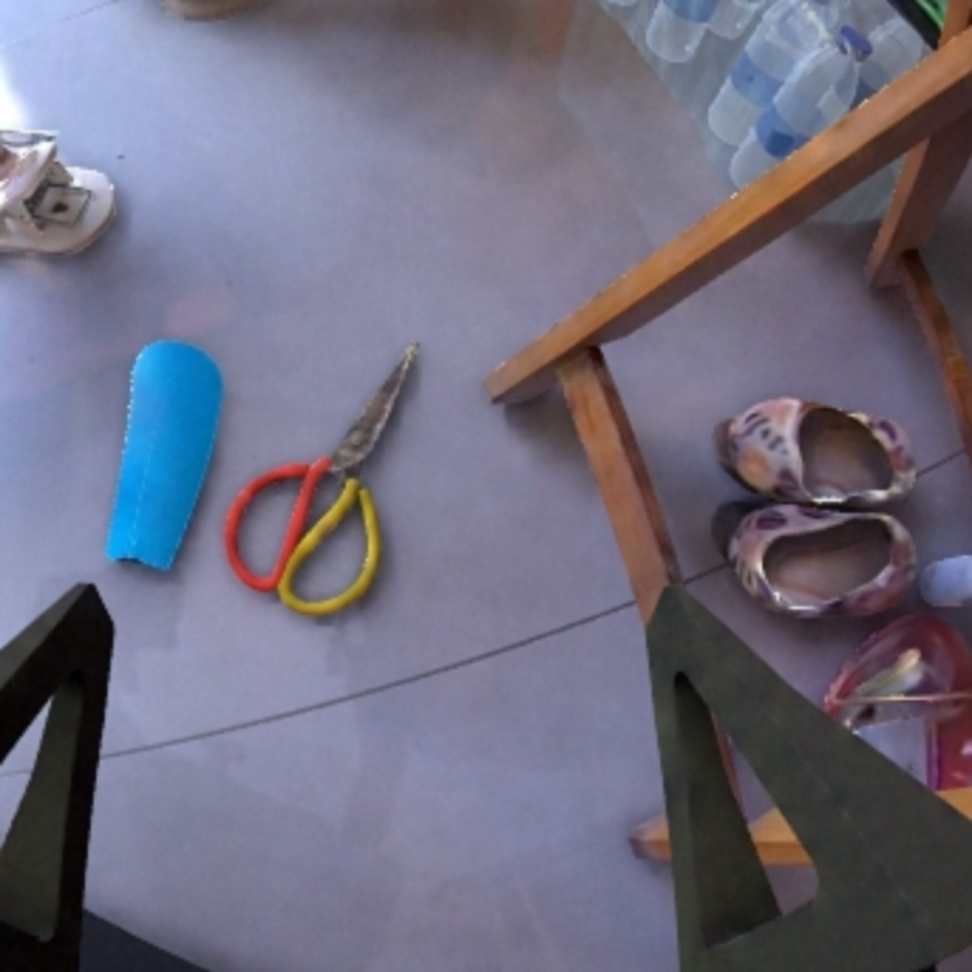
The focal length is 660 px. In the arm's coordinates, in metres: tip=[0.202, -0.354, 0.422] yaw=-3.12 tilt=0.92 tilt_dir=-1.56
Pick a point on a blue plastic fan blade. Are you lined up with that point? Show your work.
Blue plastic fan blade: at (168, 463)
Going straight down, the gripper lands at: (383, 613)
Gap right in the image ≈ -0.150 m
Gap up in the image ≈ 0.099 m
Image right, in the arm's axes = (cos(yaw), sin(yaw)) = (cos(-3.12), sin(-3.12)) = (-1.000, -0.022)
Image up, in the arm's axes = (-sin(yaw), cos(yaw)) = (0.022, -1.000)
Move = gap right * image right + gap up * image up = -0.150 * (-1.000, -0.022) + 0.099 * (0.022, -1.000) = (0.152, -0.096) m
Goal = tip + move = (0.202, -0.354) + (0.152, -0.096) = (0.354, -0.450) m
Distance to move = sqrt(0.152^2 + (-0.096)^2) = 0.180 m
Lined up (within 0.02 m)? 0.180 >= 0.02, so no
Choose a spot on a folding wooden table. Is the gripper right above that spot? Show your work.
Folding wooden table: at (936, 94)
Going straight down, the gripper lands at: (383, 613)
Gap right in the image ≈ 0.238 m
Gap up in the image ≈ 0.199 m
Image right, in the arm's axes = (cos(yaw), sin(yaw)) = (cos(-3.12), sin(-3.12)) = (-1.000, -0.022)
Image up, in the arm's axes = (-sin(yaw), cos(yaw)) = (0.022, -1.000)
Move = gap right * image right + gap up * image up = 0.238 * (-1.000, -0.022) + 0.199 * (0.022, -1.000) = (-0.234, -0.204) m
Goal = tip + move = (0.202, -0.354) + (-0.234, -0.204) = (-0.032, -0.558) m
Distance to move = sqrt((-0.234)^2 + (-0.204)^2) = 0.310 m
Lined up (within 0.02 m)? 0.310 >= 0.02, so no
